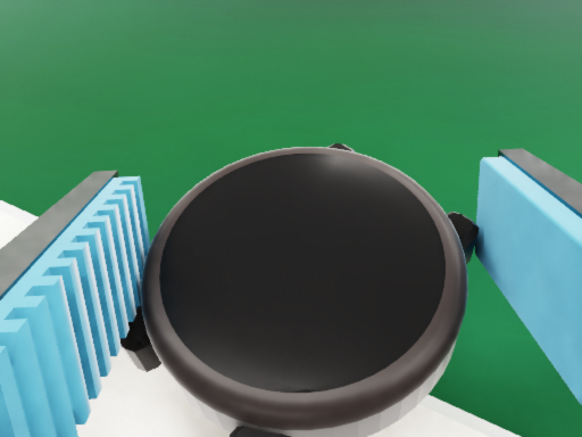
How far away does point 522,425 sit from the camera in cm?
13.1

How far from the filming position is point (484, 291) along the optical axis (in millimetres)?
152

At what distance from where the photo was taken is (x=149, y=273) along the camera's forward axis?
3.18 inches

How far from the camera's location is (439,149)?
18.3 centimetres

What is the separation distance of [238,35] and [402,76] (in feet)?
0.21

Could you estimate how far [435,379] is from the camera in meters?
0.08

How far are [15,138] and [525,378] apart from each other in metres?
0.17

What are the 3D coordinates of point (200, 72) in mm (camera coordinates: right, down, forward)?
(-32, -52, 210)

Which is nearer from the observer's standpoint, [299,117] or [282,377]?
[282,377]

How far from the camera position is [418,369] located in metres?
0.07

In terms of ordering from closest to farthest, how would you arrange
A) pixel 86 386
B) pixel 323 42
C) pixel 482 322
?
pixel 86 386
pixel 482 322
pixel 323 42

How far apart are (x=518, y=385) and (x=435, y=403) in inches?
1.79

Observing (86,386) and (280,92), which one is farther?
(280,92)

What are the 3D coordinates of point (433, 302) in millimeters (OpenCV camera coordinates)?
(18, 10, 74)

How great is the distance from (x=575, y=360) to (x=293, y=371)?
30 mm

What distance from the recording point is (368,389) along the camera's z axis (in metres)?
0.07

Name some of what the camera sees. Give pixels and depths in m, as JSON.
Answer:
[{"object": "black watch case", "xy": [316, 339], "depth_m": 0.072}]

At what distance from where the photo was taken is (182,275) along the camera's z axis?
0.08m
